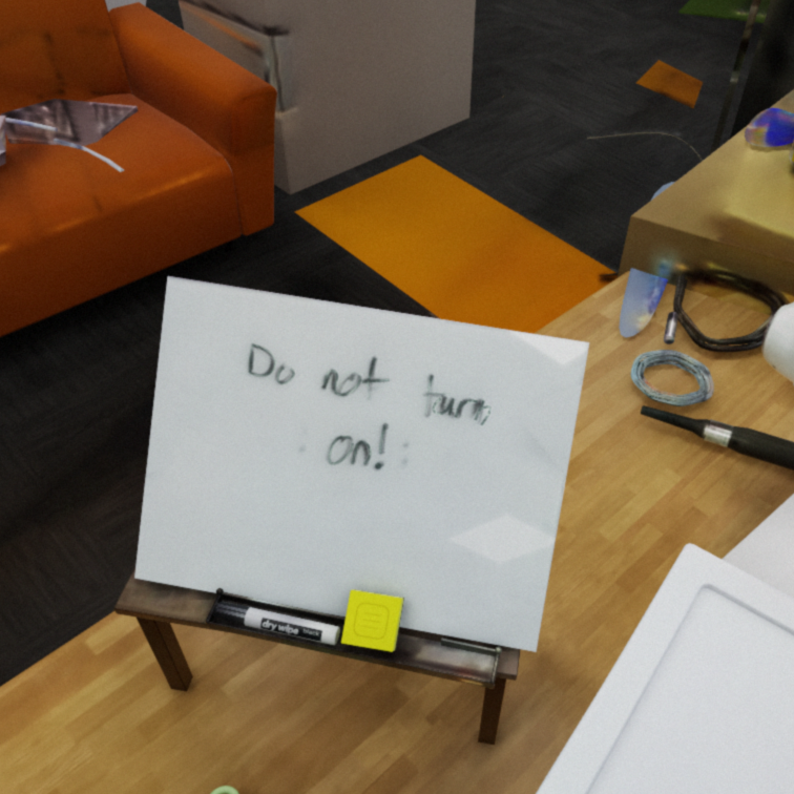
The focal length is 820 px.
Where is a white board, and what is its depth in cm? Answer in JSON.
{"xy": [336, 450], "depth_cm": 77.8}
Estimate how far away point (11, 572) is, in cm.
184.9
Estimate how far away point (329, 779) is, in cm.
88.9
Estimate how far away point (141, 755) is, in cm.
89.6
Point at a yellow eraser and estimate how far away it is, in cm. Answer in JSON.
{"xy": [378, 629], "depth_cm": 76.5}
